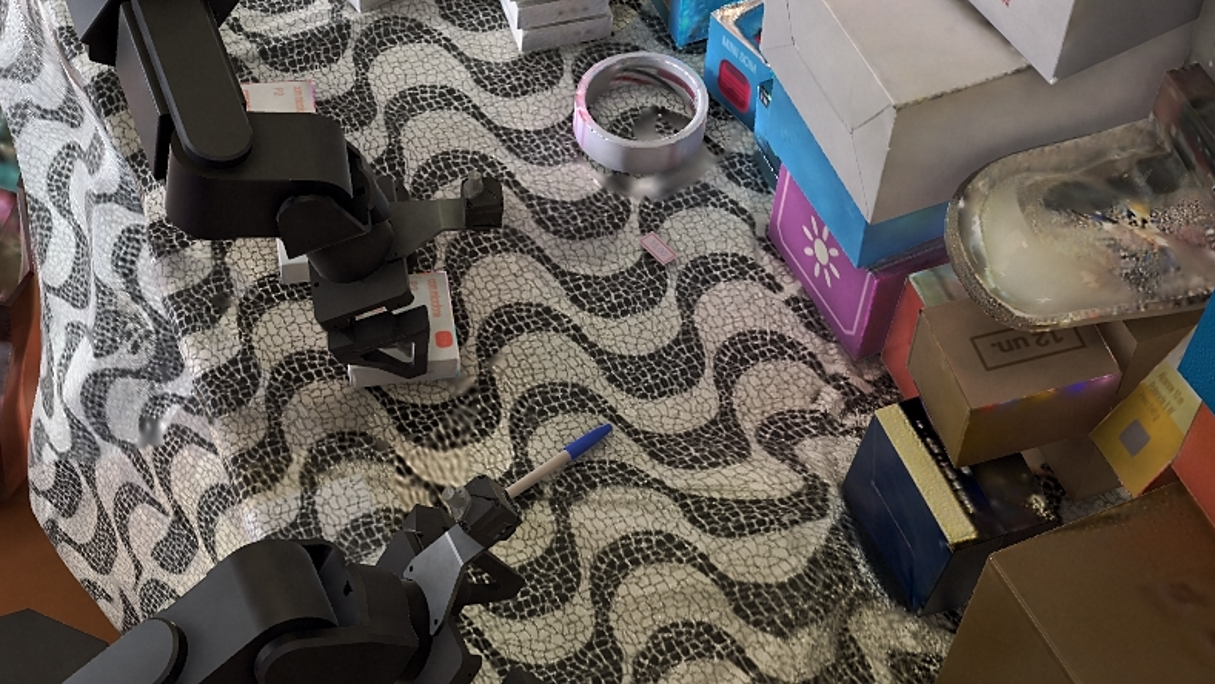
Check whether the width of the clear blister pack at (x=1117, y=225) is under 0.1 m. no
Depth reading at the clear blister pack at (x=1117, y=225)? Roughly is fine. 1.4 m
